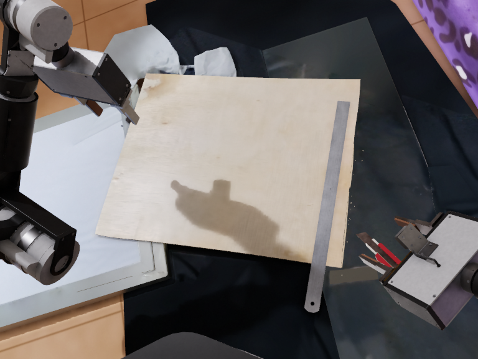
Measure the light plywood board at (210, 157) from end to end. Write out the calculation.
Physical size ≈ 50.5 cm
Edge pixels: (122, 148), (350, 173)
Apparent size = √((350 - 122)² + (173 - 148)²) = 229 px
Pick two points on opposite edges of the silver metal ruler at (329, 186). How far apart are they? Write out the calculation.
Physical size ≈ 43.8 cm
Edge pixels: (311, 312), (343, 100)
Apparent size = √((343 - 311)² + (312 - 100)²) = 214 px
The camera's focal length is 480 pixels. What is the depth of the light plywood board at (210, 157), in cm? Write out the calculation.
Distance = focal length × physical size / apparent size = 480 × 50.5 / 229 = 105.9 cm
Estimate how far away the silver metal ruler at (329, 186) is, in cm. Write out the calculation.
Distance = focal length × physical size / apparent size = 480 × 43.8 / 214 = 98.2 cm
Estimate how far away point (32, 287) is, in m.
0.99
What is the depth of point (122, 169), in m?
1.06
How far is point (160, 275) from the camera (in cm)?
94.3
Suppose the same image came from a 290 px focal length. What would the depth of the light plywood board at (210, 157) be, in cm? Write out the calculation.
Distance = focal length × physical size / apparent size = 290 × 50.5 / 229 = 64.0 cm
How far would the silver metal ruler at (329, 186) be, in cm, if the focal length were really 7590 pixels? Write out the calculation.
Distance = focal length × physical size / apparent size = 7590 × 43.8 / 214 = 1553.5 cm
